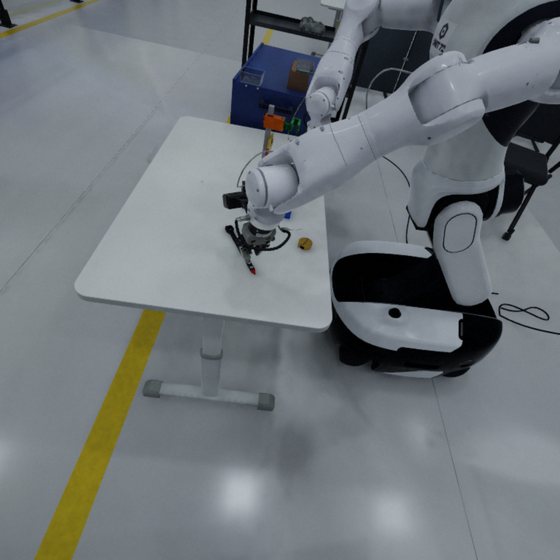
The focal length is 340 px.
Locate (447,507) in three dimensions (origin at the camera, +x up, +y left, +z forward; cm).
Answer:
(-82.3, -60.7, 123.7)

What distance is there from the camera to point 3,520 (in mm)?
1012

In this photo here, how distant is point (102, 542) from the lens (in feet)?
3.336

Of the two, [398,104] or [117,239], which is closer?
[398,104]

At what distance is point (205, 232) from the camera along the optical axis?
3.119ft

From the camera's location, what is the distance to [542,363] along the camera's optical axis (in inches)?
69.59

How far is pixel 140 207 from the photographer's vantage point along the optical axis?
980mm

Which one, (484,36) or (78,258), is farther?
(78,258)

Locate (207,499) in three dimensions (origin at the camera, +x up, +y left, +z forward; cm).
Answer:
(-72.9, 24.0, 113.1)

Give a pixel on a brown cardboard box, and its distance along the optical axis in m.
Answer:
(301, 79), 1.385 m

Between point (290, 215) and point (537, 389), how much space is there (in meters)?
1.529

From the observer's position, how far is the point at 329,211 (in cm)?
236.7

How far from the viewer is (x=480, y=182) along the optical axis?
95.7cm

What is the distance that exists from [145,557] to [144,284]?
2.765 feet

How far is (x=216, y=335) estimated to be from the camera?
39.93 inches

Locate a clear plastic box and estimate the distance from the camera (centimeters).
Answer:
(256,79), 136.2 centimeters

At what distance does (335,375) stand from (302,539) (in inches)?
24.15

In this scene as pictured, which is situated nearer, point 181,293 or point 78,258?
point 181,293

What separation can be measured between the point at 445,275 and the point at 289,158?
84.8 centimetres
